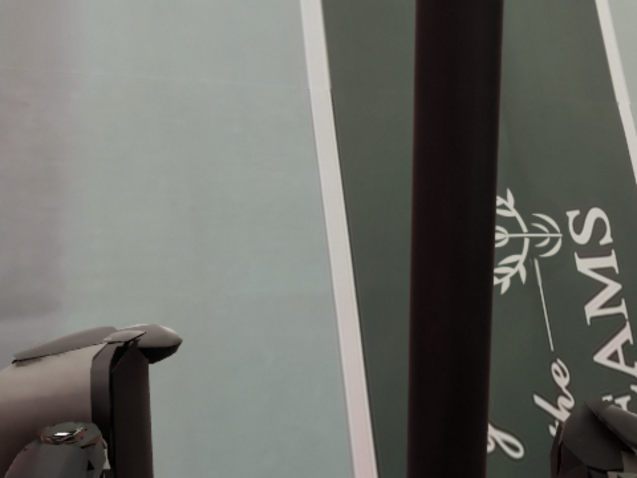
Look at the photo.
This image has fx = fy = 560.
Where along the depth axis is the spot at (447, 323), counting from the camera (centimeters)? Just the number.
Answer:
13.8
the spot at (55, 398) vs the spot at (489, 235), which is further away
Answer:
spot at (489, 235)
Distance of the spot at (90, 466) from the lens (centimeters)? Just the number.
Answer:
6.8
Estimate how far from the lens the spot at (453, 19) is. (in centimeters) Just the number.
Answer:
13.0
Check: the spot at (469, 441) nearer than 10 centimeters to camera? (Y/N)
Answer:
N
Compute the norm of the vector from the spot at (90, 466) to the spot at (447, 323). (in centimeters) Just the number.
Answer:
9.2
How far away from the viewer does the spot at (462, 437) sit (centimeters)? Just the number.
Answer:
14.1
How much is the distance from the spot at (469, 441) to the spot at (453, 19) (centimeters)? Just the number.
Answer:
10.4
